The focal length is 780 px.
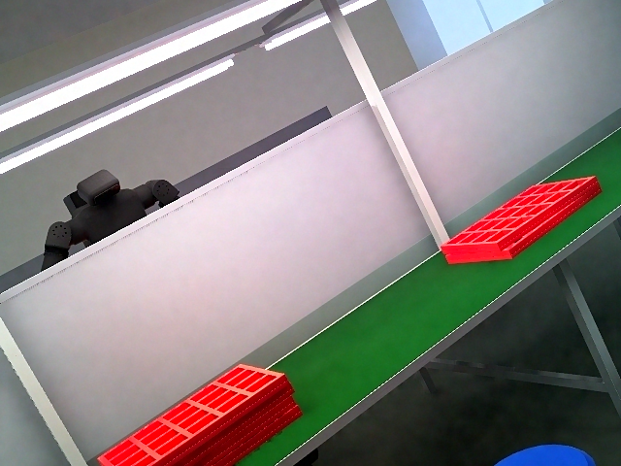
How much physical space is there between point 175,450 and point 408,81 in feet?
5.837

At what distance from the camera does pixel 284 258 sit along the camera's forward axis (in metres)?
2.830

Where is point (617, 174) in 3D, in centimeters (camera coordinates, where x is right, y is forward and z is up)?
(115.0, 293.0, 22.0)

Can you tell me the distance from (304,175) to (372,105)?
1.302 ft

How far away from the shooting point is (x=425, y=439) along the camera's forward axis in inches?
132.47

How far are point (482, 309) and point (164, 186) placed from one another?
1547 millimetres

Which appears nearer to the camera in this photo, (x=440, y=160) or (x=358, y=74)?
(x=358, y=74)

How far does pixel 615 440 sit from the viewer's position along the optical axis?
270.9 centimetres

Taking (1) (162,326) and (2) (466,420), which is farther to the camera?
(2) (466,420)

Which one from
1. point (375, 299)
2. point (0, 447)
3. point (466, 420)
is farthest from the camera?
point (466, 420)

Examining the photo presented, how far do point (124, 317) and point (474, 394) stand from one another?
5.678 feet

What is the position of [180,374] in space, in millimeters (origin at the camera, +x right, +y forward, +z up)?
(-435, 2625, -474)

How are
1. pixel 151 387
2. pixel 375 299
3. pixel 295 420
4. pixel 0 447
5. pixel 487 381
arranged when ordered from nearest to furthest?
pixel 295 420
pixel 0 447
pixel 151 387
pixel 375 299
pixel 487 381

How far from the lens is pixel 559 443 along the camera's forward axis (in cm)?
285.6

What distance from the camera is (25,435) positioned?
94.13 inches

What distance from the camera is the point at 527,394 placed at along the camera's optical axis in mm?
3307

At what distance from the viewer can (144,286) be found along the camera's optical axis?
8.497ft

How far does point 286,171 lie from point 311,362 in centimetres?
71.9

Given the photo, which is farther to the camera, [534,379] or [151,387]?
[534,379]

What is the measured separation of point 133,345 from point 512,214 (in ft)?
4.636

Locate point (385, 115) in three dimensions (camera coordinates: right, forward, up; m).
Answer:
(0.288, 2.997, 0.452)

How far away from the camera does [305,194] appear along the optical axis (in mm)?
2887

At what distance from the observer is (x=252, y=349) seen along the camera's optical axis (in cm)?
274.8
